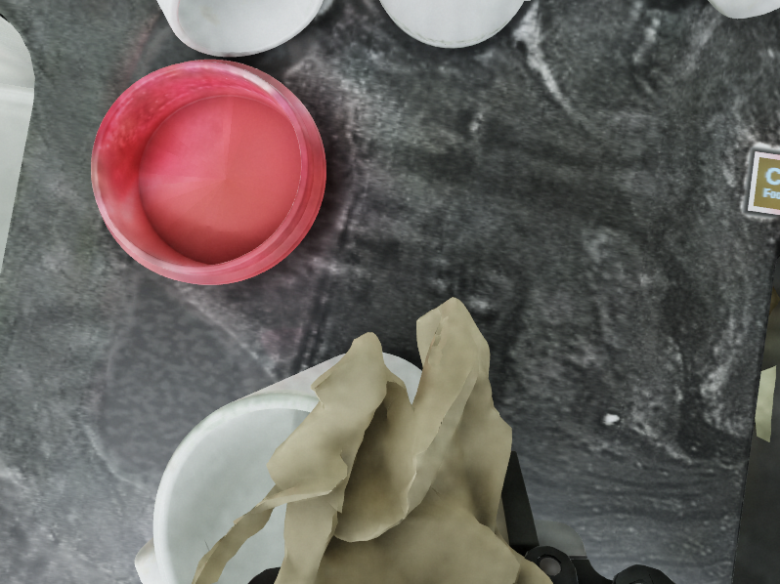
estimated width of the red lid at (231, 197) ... 3.8 inches
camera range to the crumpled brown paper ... 3.1 inches
